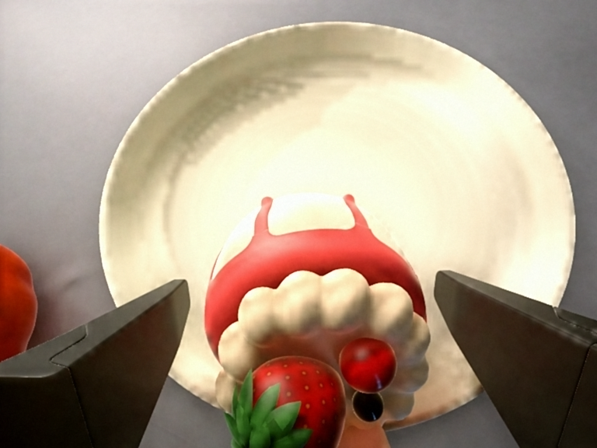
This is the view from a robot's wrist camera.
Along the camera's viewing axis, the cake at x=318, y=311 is 7.0 cm out.
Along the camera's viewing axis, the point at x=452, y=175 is 16.2 cm out.
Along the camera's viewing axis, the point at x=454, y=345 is 12.4 cm out.
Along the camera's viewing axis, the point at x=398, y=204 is 15.9 cm out.
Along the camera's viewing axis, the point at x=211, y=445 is 12.6 cm out.
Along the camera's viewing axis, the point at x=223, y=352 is 7.7 cm out.
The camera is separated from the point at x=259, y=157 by 17.8 cm.
